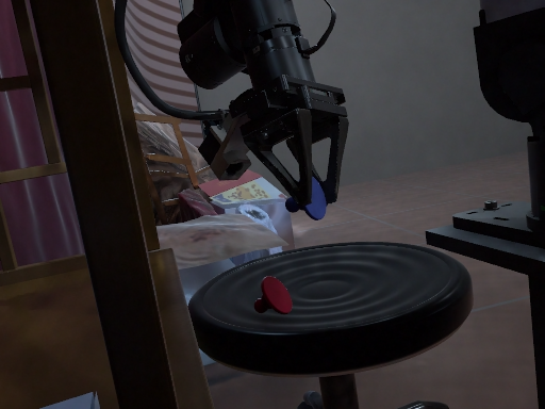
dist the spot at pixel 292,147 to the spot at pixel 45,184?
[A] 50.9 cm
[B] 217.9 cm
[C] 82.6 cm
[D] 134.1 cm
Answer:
C
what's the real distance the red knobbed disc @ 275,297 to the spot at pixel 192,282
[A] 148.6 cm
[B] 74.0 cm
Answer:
B
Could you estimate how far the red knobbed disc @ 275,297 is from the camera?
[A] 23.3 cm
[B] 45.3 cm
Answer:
B
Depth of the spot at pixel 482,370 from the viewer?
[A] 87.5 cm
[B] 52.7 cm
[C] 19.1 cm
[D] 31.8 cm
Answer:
A
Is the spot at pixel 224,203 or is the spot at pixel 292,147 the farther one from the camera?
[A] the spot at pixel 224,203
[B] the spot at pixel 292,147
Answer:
A
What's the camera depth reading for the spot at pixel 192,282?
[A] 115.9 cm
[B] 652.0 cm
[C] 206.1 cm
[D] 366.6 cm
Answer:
A
